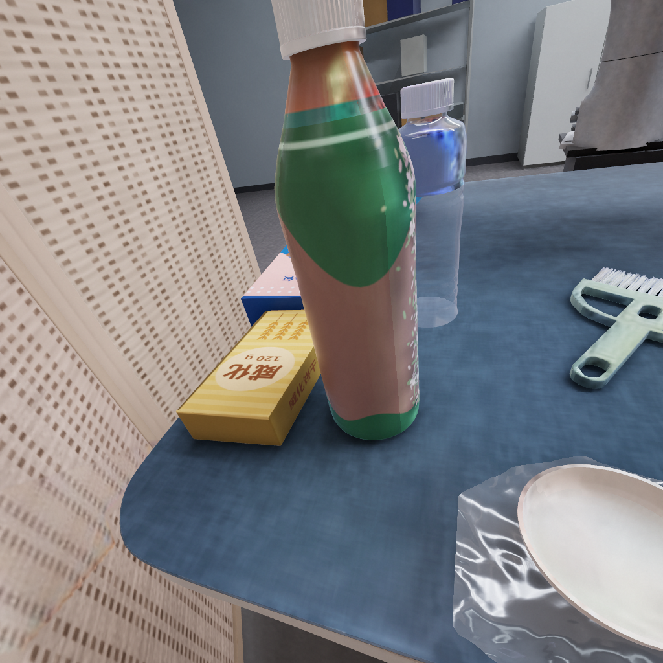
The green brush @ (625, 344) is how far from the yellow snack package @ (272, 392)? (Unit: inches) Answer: I'd say 9.6 inches.
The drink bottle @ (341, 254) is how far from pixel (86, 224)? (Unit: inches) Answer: I'd say 20.3 inches.
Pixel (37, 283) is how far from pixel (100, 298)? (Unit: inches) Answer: I'd say 3.5 inches.
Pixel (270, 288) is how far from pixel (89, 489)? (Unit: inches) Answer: I'd say 13.6 inches.
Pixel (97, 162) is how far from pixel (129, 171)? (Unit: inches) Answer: I'd say 2.1 inches.
